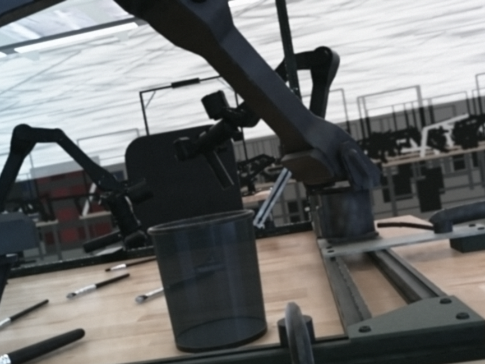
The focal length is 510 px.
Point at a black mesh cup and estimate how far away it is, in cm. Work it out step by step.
Location: (193, 253)
Edges: (163, 291), (260, 275)
Size in the image = √((260 - 163)² + (291 - 275)²) = 98 px
Physical size ≈ 7.6 cm
Depth = focal length × physical size / size in the image = 510 × 7.6 / 98 = 39.6 cm
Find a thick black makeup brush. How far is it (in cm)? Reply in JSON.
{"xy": [9, 358], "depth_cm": 43.1}
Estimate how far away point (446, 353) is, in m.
0.293
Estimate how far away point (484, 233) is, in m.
0.574
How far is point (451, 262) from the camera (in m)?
0.549
